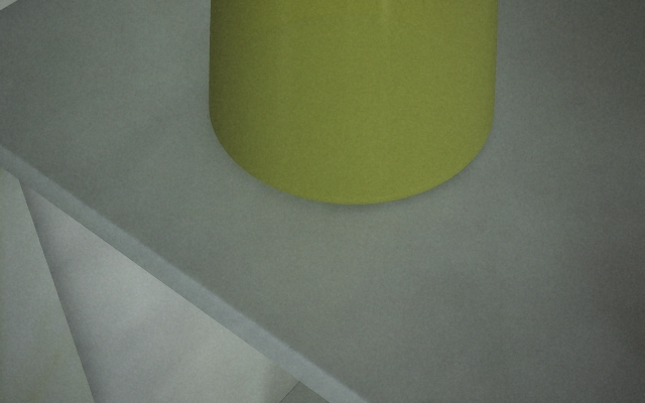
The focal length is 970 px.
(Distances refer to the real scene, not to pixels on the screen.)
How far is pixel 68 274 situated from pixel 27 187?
5.4 cm

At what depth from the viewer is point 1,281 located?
0.306 m

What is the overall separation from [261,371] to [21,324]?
0.852 feet

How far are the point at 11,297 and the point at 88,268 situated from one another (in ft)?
0.230

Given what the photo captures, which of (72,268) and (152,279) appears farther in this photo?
(152,279)

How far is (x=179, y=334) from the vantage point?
470mm

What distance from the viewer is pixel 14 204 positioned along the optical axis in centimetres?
30.6

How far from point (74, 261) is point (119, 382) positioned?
94 mm

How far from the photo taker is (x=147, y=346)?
0.451 m

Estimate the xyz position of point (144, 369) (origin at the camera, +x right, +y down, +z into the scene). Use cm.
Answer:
(-8.4, 8.0, 45.9)

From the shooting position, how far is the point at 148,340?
17.67 inches

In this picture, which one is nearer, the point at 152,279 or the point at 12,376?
the point at 12,376

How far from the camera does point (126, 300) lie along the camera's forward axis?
41.8 centimetres

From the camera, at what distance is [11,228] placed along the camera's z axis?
0.307 m

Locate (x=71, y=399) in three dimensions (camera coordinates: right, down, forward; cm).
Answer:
(-9.9, 7.8, 38.2)

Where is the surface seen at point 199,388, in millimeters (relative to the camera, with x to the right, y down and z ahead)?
(-66, 100, 515)

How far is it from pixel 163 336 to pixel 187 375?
4.8cm

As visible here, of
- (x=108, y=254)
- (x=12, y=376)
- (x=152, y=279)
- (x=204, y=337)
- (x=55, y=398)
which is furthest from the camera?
(x=204, y=337)

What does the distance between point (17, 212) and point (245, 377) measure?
0.271 metres

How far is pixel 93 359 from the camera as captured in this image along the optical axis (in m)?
0.419

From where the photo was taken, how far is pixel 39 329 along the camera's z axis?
34.1 centimetres

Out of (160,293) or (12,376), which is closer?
(12,376)

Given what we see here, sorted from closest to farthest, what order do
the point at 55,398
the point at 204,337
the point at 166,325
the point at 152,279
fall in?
the point at 55,398 < the point at 152,279 < the point at 166,325 < the point at 204,337
